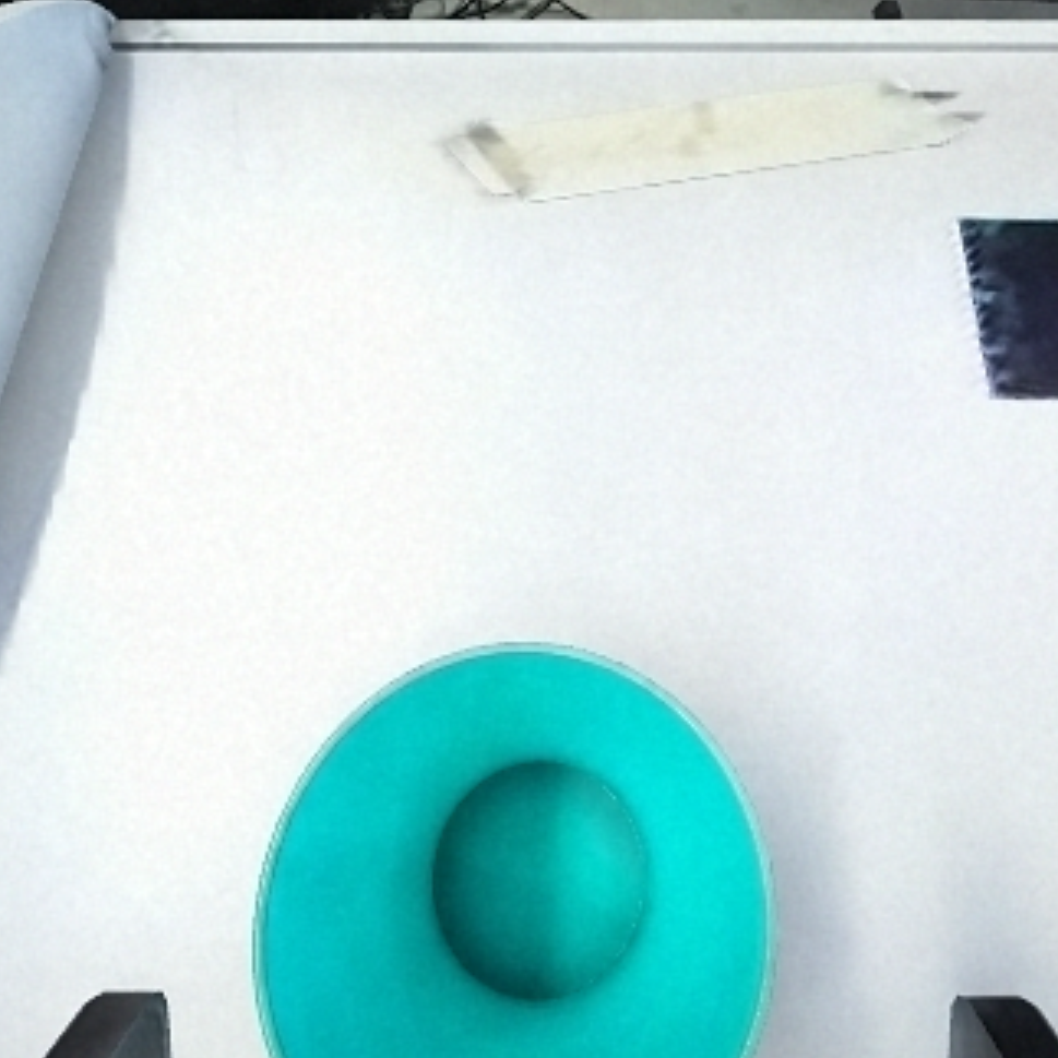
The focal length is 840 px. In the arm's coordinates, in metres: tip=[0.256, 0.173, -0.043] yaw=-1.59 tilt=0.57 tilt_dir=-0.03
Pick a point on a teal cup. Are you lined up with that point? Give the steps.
Teal cup: pixel (538, 872)
Spot straight below the gripper: (568, 957)
Error right in the image: about -0.004 m
Error up in the image: about 0.012 m
Image right, in the arm's axes = (cos(yaw), sin(yaw)) = (cos(-1.59), sin(-1.59)) = (-0.019, -1.000)
Image up, in the arm's axes = (-sin(yaw), cos(yaw)) = (1.000, -0.019)
Move = error right * image right + error up * image up = -0.004 * (-0.019, -1.000) + 0.012 * (1.000, -0.019) = (0.012, 0.004) m
Goal = tip + move = (0.256, 0.173) + (0.012, 0.004) = (0.268, 0.177) m
Length of the move = sqrt(0.012^2 + 0.004^2) = 0.013 m
Lined up (within 0.02 m)? 0.013 < 0.02, so yes
